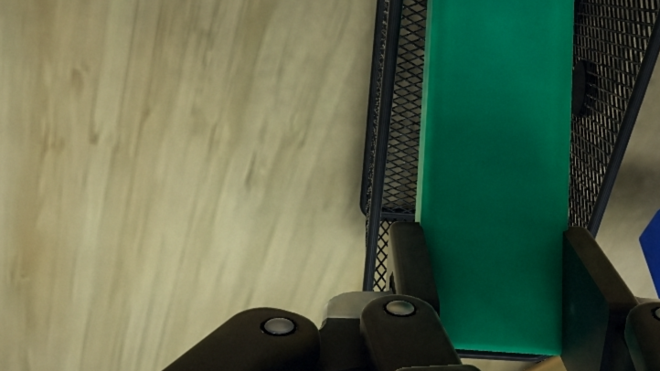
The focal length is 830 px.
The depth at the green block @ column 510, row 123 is 0.166 metres.
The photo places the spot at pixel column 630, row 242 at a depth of 0.301 metres.
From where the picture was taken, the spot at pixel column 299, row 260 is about 0.315 metres away.
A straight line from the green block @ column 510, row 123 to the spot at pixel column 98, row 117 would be 0.156 metres long.
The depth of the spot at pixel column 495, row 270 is 0.162 metres.
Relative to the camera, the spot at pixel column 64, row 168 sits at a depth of 0.290 metres.
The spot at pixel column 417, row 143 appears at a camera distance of 0.271 metres.
